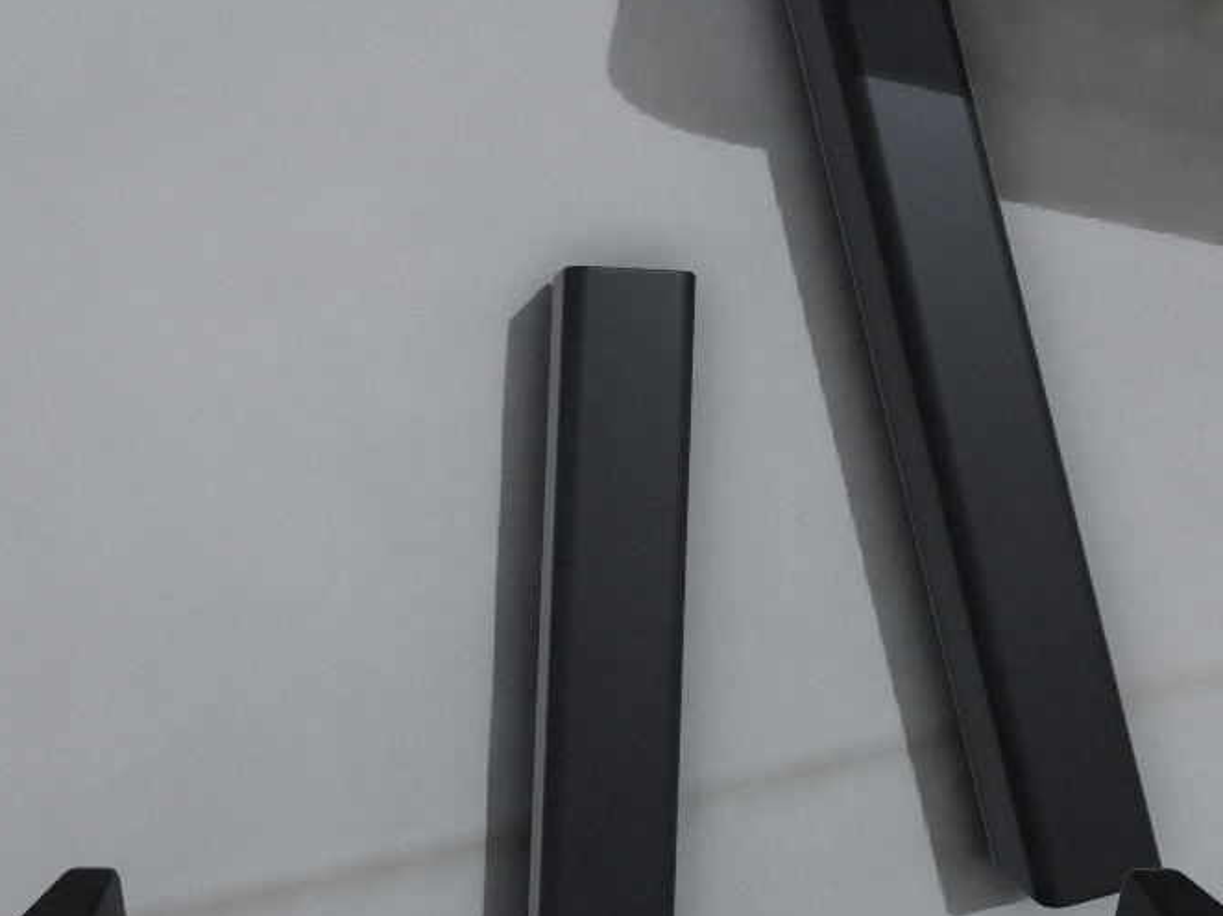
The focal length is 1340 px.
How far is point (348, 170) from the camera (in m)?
0.239
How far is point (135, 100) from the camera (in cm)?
23.7
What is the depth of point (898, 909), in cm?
23.9
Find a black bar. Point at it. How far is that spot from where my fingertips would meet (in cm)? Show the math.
Where the fingertips would meet: pixel (619, 911), depth ≈ 11.8 cm
Black bar: pixel (601, 905), depth ≈ 21.3 cm
Ahead = object depth − fingertip depth = 21.3 − 11.8 = 9.5 cm
Right of the fingertips ≈ 0.5 cm
Down from the fingertips ≈ 4.2 cm
Distance = √(ahead² + right² + down²) = √(9.5² + 0.5² + 4.2²) = 10.4 cm
